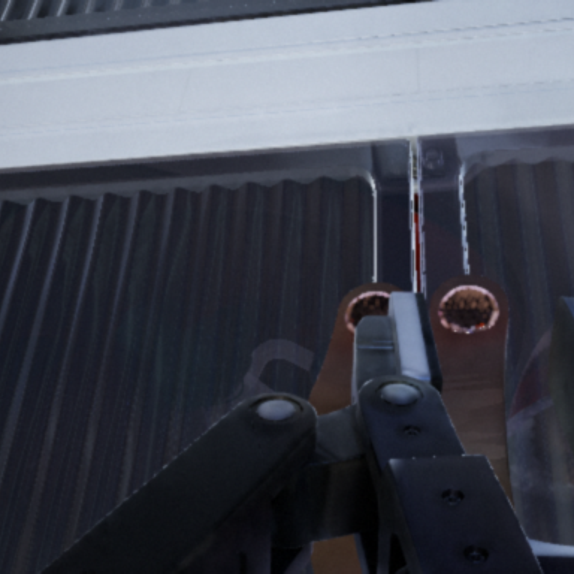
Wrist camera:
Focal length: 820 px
How much space is there between your fingertips and the spot at <538, 94> in centimeters?

11.6

For alignment with the spot at <564, 48>, would you move the gripper left or right?

right

to get to the spot at <366, 138>, which way does the gripper go and how far on each axis
In centimeters, please. Positive means right and up and forward.

-2.0, 2.0, 10.2

How far in the gripper's pointing direction does the spot at <564, 48> lie beyond the fingertips in centimeters?

12.1

